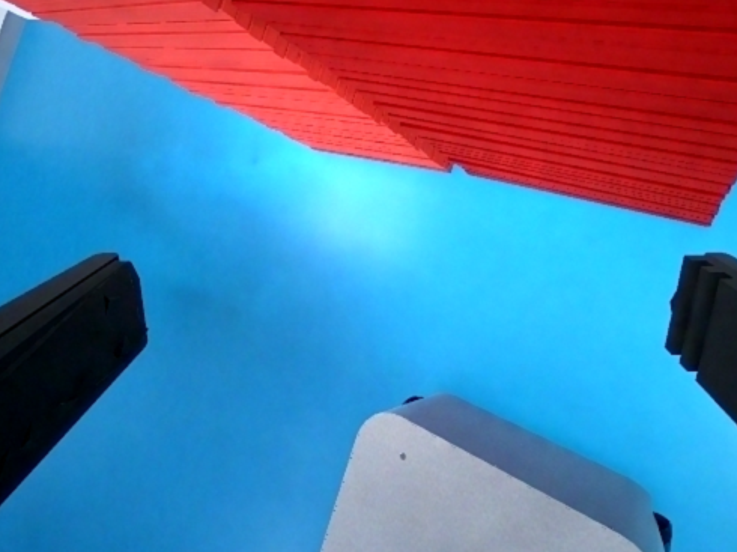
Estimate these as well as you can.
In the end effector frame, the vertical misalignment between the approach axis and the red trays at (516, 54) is 5 cm up.
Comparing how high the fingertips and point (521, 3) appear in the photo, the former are lower.
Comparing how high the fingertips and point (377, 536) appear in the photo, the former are higher.
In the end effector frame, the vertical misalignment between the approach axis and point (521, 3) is 8 cm up.
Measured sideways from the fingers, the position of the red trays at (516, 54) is 11 cm to the right.
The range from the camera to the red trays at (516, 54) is 46 cm.
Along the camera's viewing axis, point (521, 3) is 36 cm out.
